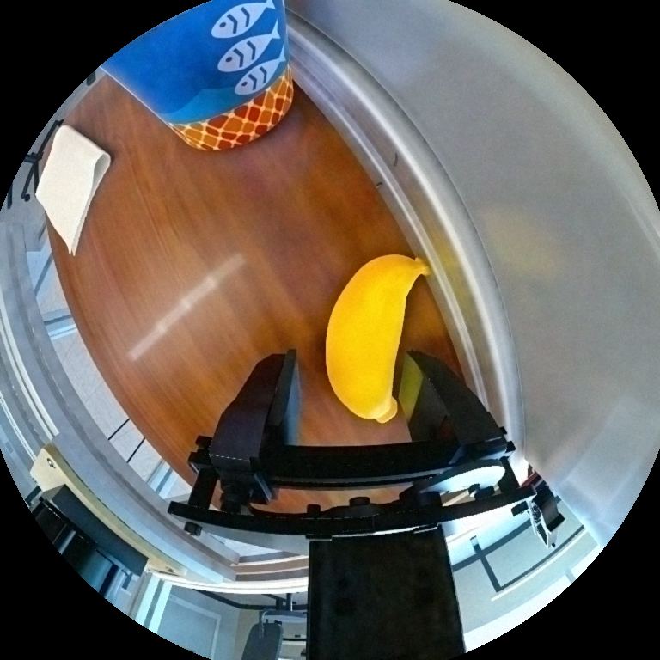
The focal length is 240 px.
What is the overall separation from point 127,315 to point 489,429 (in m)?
0.170

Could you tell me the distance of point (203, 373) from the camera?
0.113 meters

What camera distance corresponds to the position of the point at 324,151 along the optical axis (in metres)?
0.091

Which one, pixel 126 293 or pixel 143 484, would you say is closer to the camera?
pixel 126 293

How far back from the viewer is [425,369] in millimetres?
78

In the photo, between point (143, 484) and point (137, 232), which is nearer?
point (137, 232)

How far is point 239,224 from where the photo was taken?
97mm

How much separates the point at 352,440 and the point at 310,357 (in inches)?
2.20

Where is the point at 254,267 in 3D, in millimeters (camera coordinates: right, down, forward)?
(-34, -28, 102)

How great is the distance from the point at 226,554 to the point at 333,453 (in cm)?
23.0

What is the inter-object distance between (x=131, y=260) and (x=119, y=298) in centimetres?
2.3

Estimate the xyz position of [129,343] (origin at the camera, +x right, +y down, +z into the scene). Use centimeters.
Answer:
(-11.7, 0.8, 10.7)

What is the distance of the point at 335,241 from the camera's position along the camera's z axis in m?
0.101

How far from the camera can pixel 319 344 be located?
0.367ft

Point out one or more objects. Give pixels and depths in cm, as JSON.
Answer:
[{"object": "white folded cloth", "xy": [70, 243], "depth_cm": 8.5}, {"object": "yellow banana", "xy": [371, 346], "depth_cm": 8.4}]

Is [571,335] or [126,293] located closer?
[571,335]

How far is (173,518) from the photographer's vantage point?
13.2 cm

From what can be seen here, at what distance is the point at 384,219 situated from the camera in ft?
0.327
